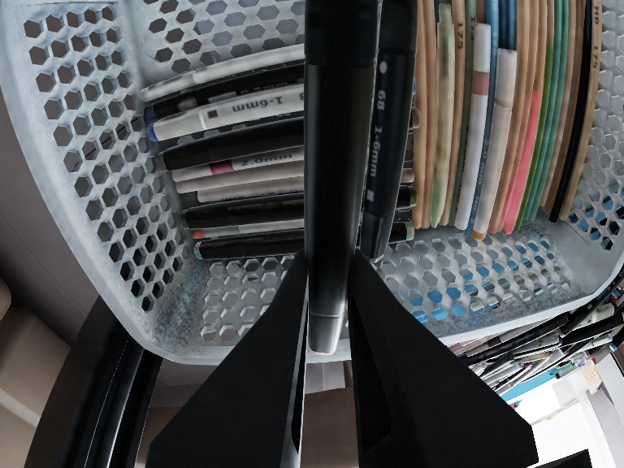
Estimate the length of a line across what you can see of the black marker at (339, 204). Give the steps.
True size ≈ 1.4 cm
Edges: (303, 204), (361, 204)
Size in pixels = 361 − 303 = 58 px
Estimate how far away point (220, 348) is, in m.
0.18
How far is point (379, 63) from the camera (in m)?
0.12
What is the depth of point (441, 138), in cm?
16.4
